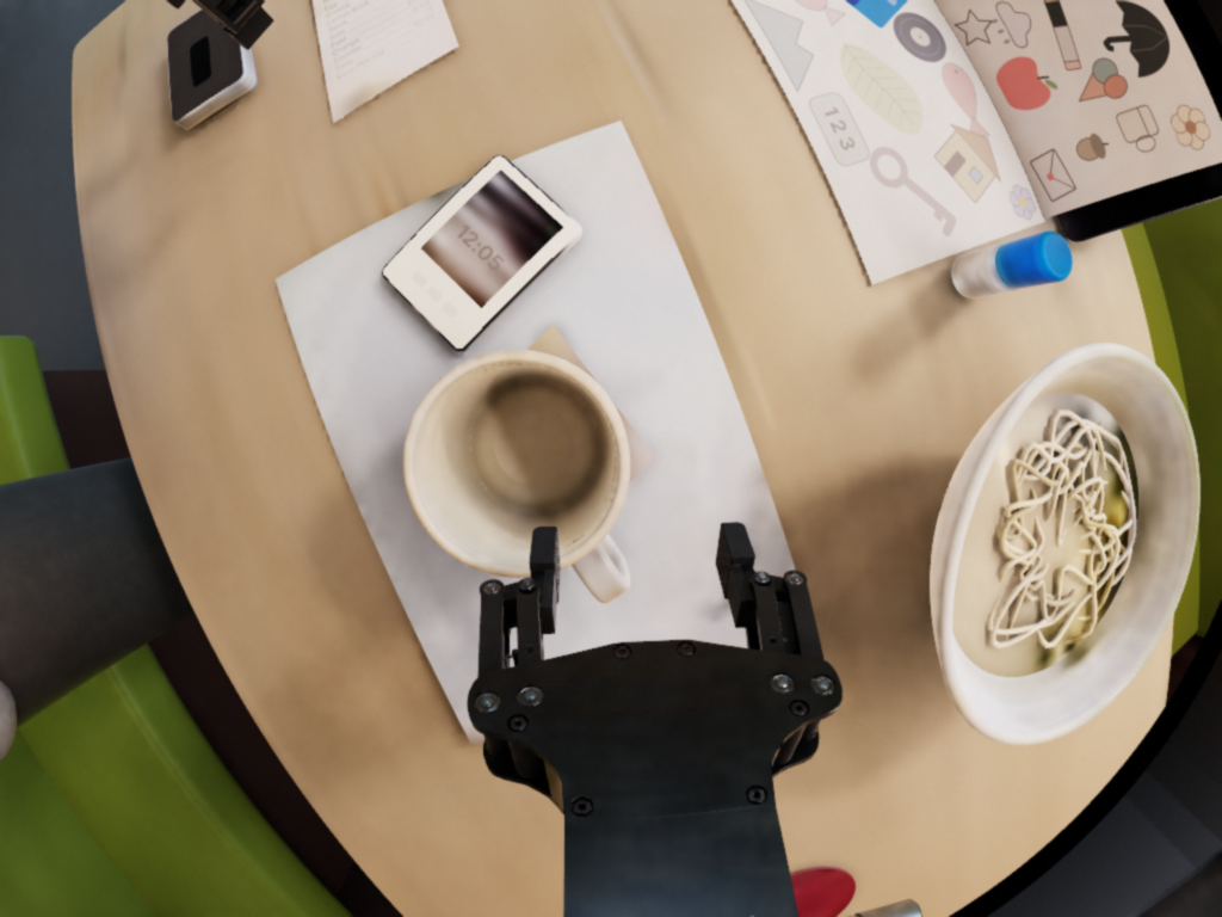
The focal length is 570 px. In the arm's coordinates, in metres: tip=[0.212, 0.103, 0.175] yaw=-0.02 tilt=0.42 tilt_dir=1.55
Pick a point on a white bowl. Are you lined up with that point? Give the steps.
White bowl: at (1062, 478)
Going straight down, the gripper lands at: (624, 492)
Offset right in the picture ≈ 0.220 m
Offset up in the picture ≈ 0.011 m
Picture right, in the arm's axes = (cos(yaw), sin(yaw)) = (cos(-0.02), sin(-0.02)) = (1.000, -0.020)
Picture up, in the arm's axes = (-sin(yaw), cos(yaw)) = (0.020, 1.000)
Move = offset right × picture right + offset up × picture up = 0.220 × (1.000, -0.020) + 0.011 × (0.020, 1.000) = (0.220, 0.007) m
Goal = tip + move = (0.212, 0.103) + (0.220, 0.007) = (0.432, 0.110) m
Distance to move = √(0.220² + 0.007²) = 0.220 m
Lined up (within 0.02 m)? 0.220 ≥ 0.02, so no
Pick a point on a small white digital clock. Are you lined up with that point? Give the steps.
Small white digital clock: at (451, 291)
Going straight down, the gripper lands at: (624, 492)
Offset right in the picture ≈ -0.084 m
Offset up in the picture ≈ 0.103 m
Picture right, in the arm's axes = (cos(yaw), sin(yaw)) = (cos(-0.02), sin(-0.02)) = (1.000, -0.020)
Picture up, in the arm's axes = (-sin(yaw), cos(yaw)) = (0.020, 1.000)
Move = offset right × picture right + offset up × picture up = -0.084 × (1.000, -0.020) + 0.103 × (0.020, 1.000) = (-0.082, 0.105) m
Goal = tip + move = (0.212, 0.103) + (-0.082, 0.105) = (0.130, 0.208) m
Distance to move = √((-0.082)² + 0.105²) = 0.133 m
Lined up (within 0.02 m)? 0.133 ≥ 0.02, so no
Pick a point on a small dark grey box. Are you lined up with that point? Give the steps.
Small dark grey box: at (204, 43)
Going straight down, the gripper lands at: (624, 492)
Offset right in the picture ≈ -0.262 m
Offset up in the picture ≈ 0.292 m
Picture right, in the arm's axes = (cos(yaw), sin(yaw)) = (cos(-0.02), sin(-0.02)) = (1.000, -0.020)
Picture up, in the arm's axes = (-sin(yaw), cos(yaw)) = (0.020, 1.000)
Move = offset right × picture right + offset up × picture up = -0.262 × (1.000, -0.020) + 0.292 × (0.020, 1.000) = (-0.256, 0.297) m
Goal = tip + move = (0.212, 0.103) + (-0.256, 0.297) = (-0.044, 0.400) m
Distance to move = √((-0.256)² + 0.297²) = 0.392 m
Lined up (within 0.02 m)? 0.392 ≥ 0.02, so no
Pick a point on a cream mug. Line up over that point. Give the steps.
Cream mug: at (520, 447)
Going straight down, the gripper lands at: (624, 492)
Offset right in the picture ≈ -0.051 m
Offset up in the picture ≈ 0.025 m
Picture right, in the arm's axes = (cos(yaw), sin(yaw)) = (cos(-0.02), sin(-0.02)) = (1.000, -0.020)
Picture up, in the arm's axes = (-sin(yaw), cos(yaw)) = (0.020, 1.000)
Move = offset right × picture right + offset up × picture up = -0.051 × (1.000, -0.020) + 0.025 × (0.020, 1.000) = (-0.050, 0.026) m
Goal = tip + move = (0.212, 0.103) + (-0.050, 0.026) = (0.162, 0.129) m
Distance to move = √((-0.050)² + 0.026²) = 0.056 m
Lined up before moving (within 0.02 m)? 0.056 ≥ 0.02, so no
